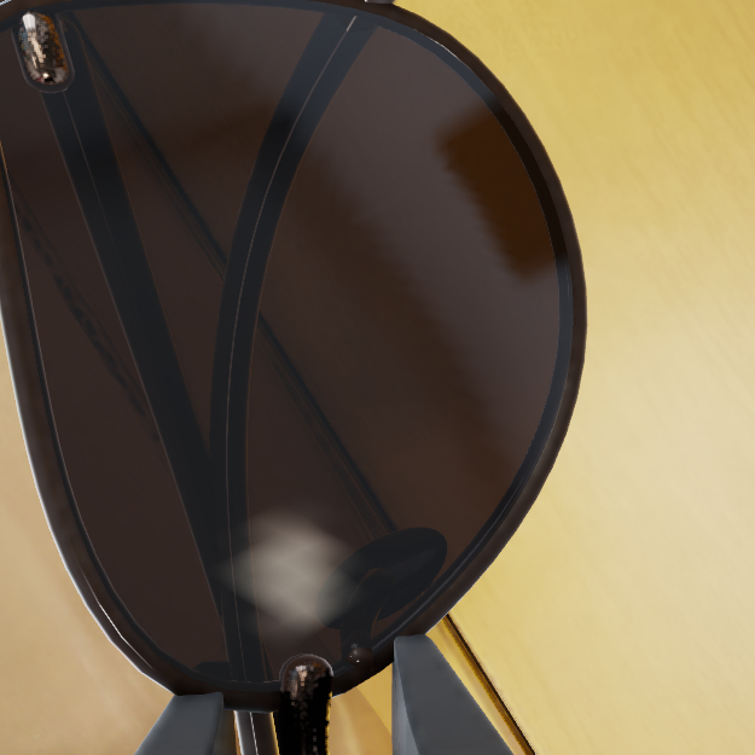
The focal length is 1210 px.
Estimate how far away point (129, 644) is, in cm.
9.9
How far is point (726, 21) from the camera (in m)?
0.239
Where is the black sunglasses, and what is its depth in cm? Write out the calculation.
Pixel: (344, 393)
Edges: (15, 402), (586, 292)
Apparent span = √((586 - 15)² + (402 - 292)²) = 581 px
True span ≈ 5.3 cm
Distance = focal length × true span / apparent span = 1210 × 5.3 / 581 = 11.0 cm
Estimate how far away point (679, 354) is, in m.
0.253
